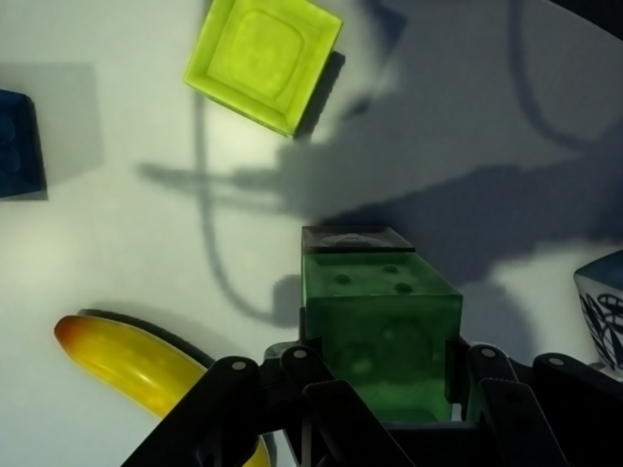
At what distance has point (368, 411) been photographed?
0.279 feet

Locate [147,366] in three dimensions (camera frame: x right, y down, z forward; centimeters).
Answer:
(-9.3, 7.6, 21.6)

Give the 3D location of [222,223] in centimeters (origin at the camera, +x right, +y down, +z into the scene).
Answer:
(-5.5, -0.6, 23.4)

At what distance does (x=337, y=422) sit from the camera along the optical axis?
3.20 inches

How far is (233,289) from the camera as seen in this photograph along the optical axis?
243mm

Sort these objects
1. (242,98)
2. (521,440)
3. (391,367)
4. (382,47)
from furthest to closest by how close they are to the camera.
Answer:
1. (382,47)
2. (242,98)
3. (391,367)
4. (521,440)

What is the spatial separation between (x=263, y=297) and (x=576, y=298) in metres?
0.208

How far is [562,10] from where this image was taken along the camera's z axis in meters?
0.215

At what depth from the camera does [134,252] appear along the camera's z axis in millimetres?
235

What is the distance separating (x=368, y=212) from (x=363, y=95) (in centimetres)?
6.9

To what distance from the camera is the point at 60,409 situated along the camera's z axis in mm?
256

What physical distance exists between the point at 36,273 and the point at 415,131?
249 millimetres

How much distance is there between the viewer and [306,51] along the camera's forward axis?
6.68 inches

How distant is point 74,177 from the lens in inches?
8.84

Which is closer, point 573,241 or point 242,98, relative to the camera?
point 242,98

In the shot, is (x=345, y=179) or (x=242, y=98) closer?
(x=242, y=98)

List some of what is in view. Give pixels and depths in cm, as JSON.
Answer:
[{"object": "yellow-green block", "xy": [293, 42], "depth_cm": 16.7}, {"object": "yellow banana", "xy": [119, 361], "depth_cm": 21.4}]

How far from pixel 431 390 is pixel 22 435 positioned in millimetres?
282
